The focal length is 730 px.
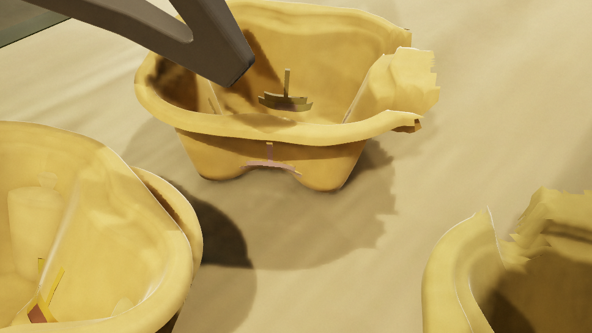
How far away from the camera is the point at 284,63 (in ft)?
1.07

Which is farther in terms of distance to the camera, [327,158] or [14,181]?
[327,158]

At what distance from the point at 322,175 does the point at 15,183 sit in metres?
0.11

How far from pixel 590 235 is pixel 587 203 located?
0.46 inches

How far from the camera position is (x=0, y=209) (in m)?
0.22

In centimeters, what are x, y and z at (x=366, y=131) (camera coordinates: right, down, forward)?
(2.4, -1.2, 24.8)

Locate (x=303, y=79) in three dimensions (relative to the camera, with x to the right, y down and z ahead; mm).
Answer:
(3, -39, 327)

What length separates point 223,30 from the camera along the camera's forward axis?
0.579 feet

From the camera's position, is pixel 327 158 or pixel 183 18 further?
pixel 327 158

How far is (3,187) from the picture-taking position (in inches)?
8.67

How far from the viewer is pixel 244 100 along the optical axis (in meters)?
0.34

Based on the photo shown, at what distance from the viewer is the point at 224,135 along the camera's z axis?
0.25 meters

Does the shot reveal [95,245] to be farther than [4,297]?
No

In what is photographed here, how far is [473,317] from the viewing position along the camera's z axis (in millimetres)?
187

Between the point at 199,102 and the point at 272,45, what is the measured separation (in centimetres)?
4.9

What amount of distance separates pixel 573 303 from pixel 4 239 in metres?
0.17

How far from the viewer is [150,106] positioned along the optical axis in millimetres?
258
